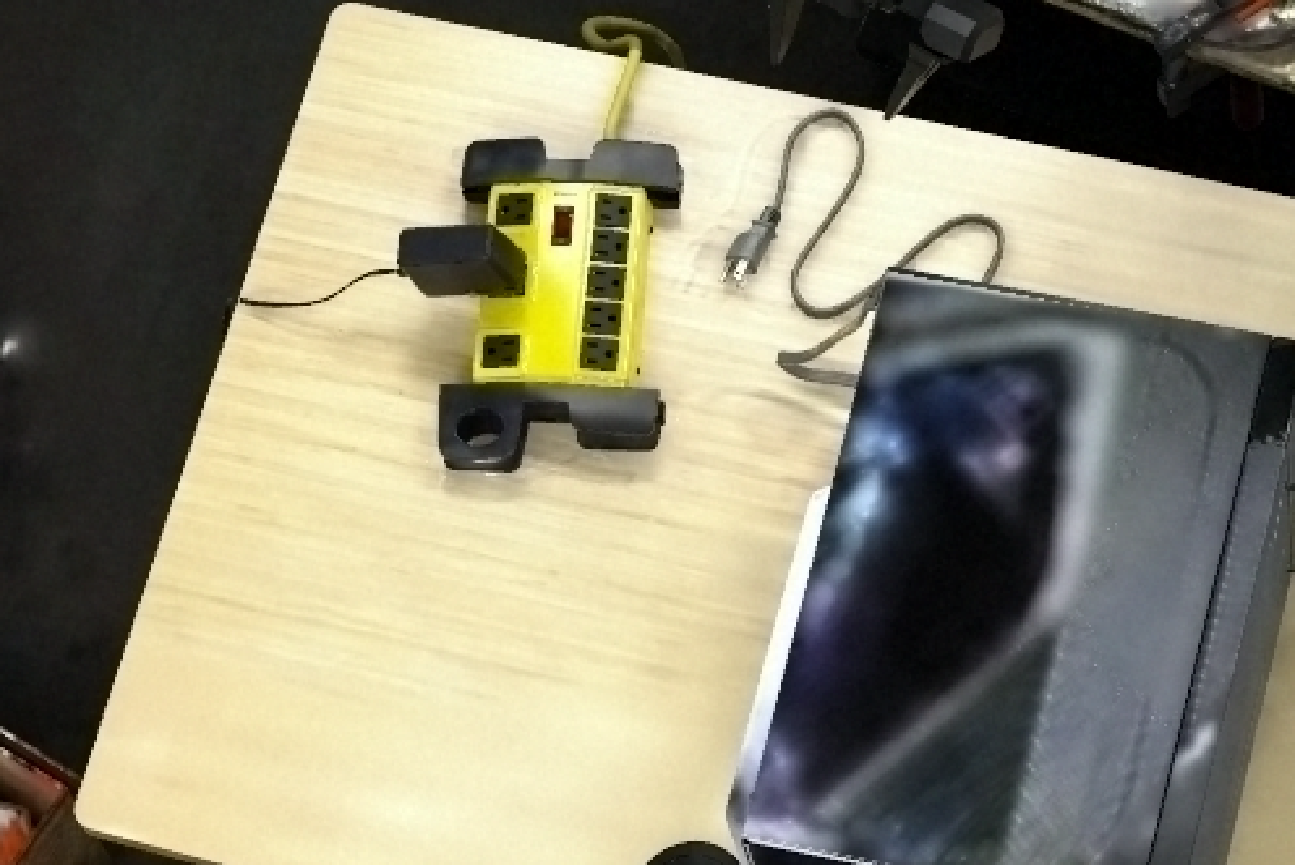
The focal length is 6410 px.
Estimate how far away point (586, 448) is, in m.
4.70
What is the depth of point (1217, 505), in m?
4.35
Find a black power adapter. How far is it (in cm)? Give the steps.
Location: (476, 275)
Edges: (396, 260), (526, 260)
Size in the image = 526 - 396 = 130 px
True size ≈ 9.7 cm
Distance from the camera = focal length × true size / size in the image = 6410 × 9.7 / 130 = 478.3 cm
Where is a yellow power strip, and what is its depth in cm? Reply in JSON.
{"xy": [528, 361], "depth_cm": 468.6}
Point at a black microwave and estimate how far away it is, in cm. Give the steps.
Location: (941, 821)
Edges: (788, 577), (1263, 703)
Size in the image = √((1263 - 788)² + (703 - 577)²) = 491 px
True size ≈ 34.2 cm
Distance from the camera = focal length × true size / size in the image = 6410 × 34.2 / 491 = 446.5 cm
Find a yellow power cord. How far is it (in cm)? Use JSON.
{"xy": [607, 45], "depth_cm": 483.7}
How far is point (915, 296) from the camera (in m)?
4.43
